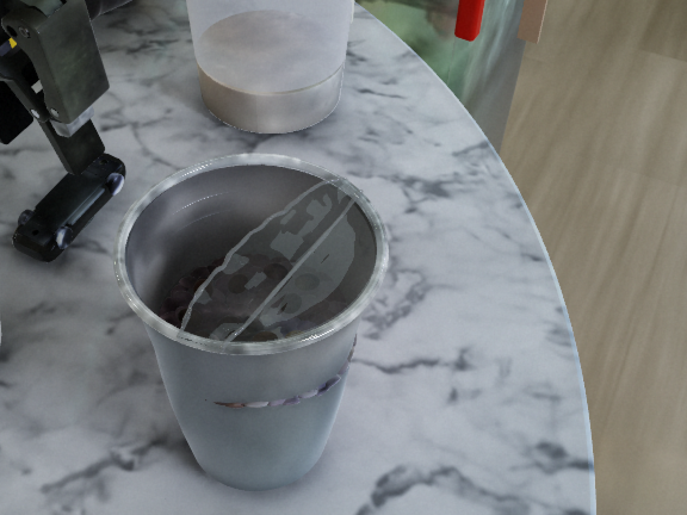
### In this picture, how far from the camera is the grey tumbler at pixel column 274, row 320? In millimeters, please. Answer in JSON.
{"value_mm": 330}

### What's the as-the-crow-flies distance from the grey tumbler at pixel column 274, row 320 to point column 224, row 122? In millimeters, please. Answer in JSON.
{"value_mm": 285}

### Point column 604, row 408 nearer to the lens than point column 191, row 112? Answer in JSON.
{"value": false}

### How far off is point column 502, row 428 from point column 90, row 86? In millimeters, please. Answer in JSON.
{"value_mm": 239}

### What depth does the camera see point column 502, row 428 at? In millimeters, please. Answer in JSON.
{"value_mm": 452}

